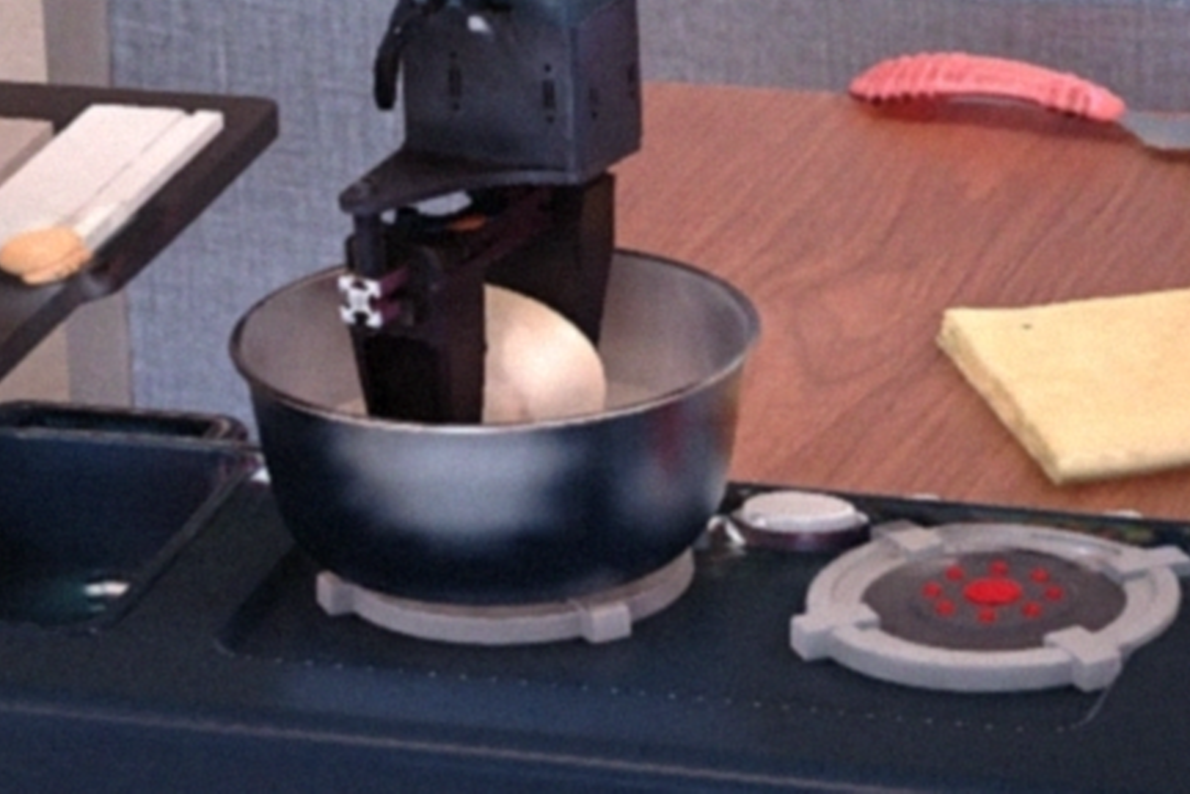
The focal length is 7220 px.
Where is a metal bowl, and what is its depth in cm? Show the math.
Location: (618, 500)
Endpoints: (259, 443), (738, 418)
Size in the image = sqrt((738 - 259)^2 + (443 - 418)^2) = 480 px
Actual size ≈ 10.6 cm
Distance = focal length * actual size / size in the image = 7220 * 10.6 / 480 = 159.4 cm
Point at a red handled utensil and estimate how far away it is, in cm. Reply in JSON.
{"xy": [904, 86], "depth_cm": 203.0}
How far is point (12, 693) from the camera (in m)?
1.56
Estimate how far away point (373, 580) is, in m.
1.58
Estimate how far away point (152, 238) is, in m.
1.99
